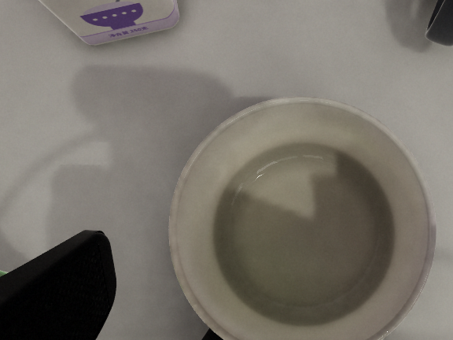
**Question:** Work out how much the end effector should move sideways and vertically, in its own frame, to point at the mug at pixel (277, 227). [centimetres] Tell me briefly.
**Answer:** Move the gripper 1.6 cm left and 4.4 cm down.

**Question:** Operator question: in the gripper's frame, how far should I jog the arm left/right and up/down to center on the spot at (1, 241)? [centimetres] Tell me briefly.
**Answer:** It's 15.8 cm left and 5.6 cm down.

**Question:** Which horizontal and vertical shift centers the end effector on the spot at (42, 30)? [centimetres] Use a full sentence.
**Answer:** Lining the jaws up with the spot at (42, 30) requires a translation of 15.2 cm left and 4.1 cm up.

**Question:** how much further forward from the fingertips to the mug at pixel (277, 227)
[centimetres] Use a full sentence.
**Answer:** For the fingertips to be even with the mug at pixel (277, 227), the arm must advance 9.2 cm.

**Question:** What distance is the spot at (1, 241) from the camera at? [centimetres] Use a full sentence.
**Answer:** The camera is separated from the spot at (1, 241) by 22.9 cm.

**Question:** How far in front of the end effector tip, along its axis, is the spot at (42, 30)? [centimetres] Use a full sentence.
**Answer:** The axial distance from the jaws to the spot at (42, 30) is 15.2 cm.

